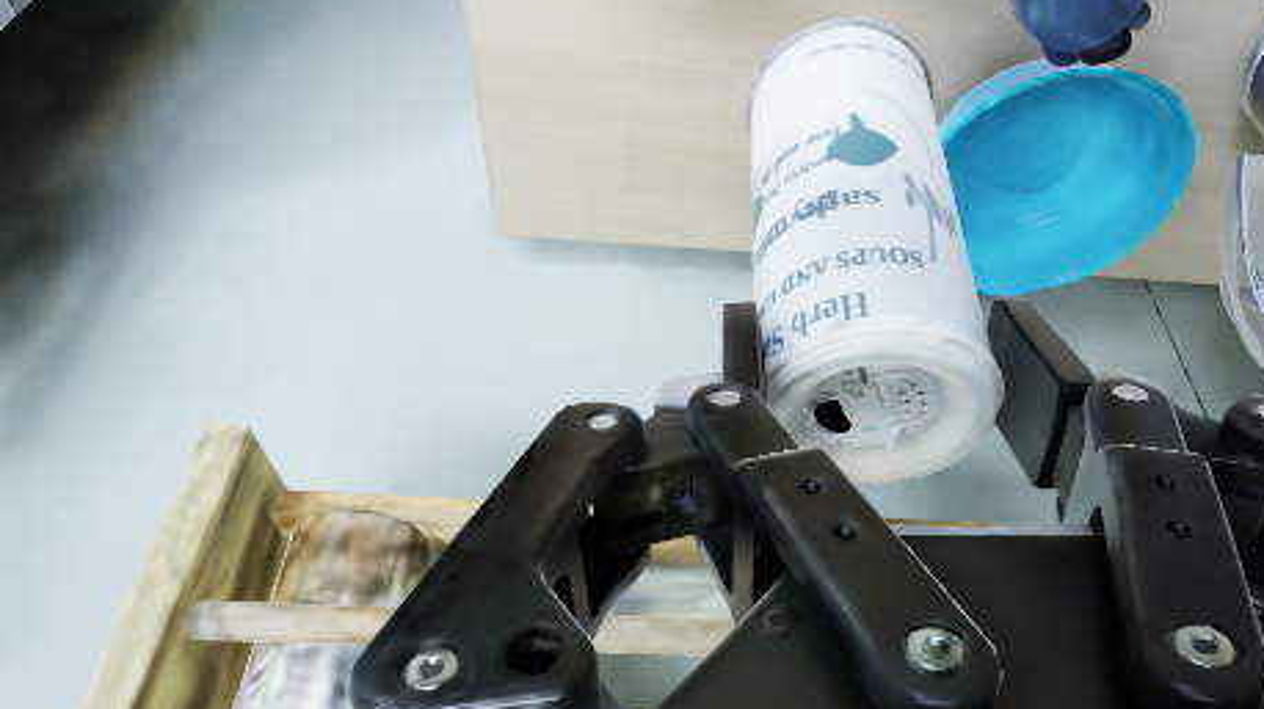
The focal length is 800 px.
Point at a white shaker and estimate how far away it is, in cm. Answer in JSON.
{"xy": [862, 197], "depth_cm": 16.2}
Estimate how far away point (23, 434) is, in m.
0.345
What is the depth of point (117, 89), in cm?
49.1
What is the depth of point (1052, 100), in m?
0.344
